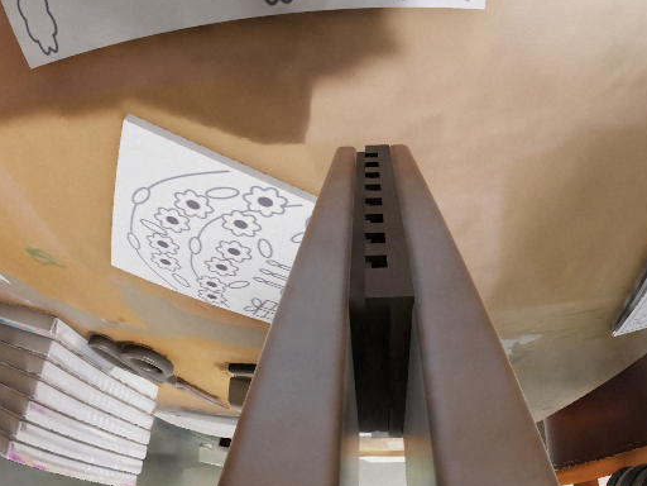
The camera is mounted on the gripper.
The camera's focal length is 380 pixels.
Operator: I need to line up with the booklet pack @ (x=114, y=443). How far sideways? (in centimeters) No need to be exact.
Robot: left: 23
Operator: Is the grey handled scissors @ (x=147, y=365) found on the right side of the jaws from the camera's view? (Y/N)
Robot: N
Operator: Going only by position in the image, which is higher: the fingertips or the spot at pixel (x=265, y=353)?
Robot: the fingertips
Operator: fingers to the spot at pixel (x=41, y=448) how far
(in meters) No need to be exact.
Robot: 0.32
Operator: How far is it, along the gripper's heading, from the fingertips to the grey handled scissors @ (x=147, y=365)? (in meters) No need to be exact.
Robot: 0.12
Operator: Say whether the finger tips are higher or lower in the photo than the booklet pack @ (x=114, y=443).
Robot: higher
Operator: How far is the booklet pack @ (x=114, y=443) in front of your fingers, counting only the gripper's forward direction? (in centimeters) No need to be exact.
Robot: 6
